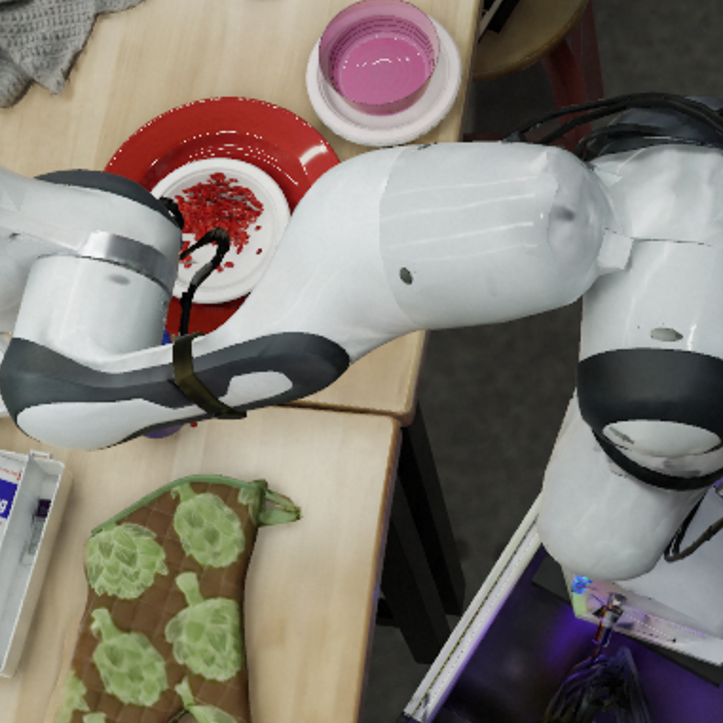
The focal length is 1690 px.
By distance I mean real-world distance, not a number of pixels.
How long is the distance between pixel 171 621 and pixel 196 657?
42 mm

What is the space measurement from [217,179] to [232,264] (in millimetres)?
89

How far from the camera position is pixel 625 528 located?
1.236 meters

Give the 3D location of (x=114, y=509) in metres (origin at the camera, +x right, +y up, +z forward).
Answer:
(-0.232, -0.139, 1.590)

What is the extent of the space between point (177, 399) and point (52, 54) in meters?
0.799

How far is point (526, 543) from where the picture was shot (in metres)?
1.622

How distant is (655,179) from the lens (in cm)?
97.0

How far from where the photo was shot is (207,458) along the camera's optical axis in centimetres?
159.7

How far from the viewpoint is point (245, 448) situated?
5.236ft

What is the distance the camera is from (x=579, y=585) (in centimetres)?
156.2

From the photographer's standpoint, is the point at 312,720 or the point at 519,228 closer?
the point at 519,228

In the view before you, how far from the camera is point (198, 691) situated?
149.0 cm

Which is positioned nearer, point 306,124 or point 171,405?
point 171,405

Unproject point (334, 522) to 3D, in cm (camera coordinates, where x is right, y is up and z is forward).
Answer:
(-2.5, -14.9, 156.0)

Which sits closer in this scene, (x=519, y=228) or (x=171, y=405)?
(x=519, y=228)

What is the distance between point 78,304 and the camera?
1.099m

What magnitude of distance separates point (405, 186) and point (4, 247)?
0.293m

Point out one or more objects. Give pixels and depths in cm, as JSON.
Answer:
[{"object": "pink bowl", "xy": [380, 84], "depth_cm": 170.1}, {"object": "white box", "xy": [12, 594], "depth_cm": 156.9}]
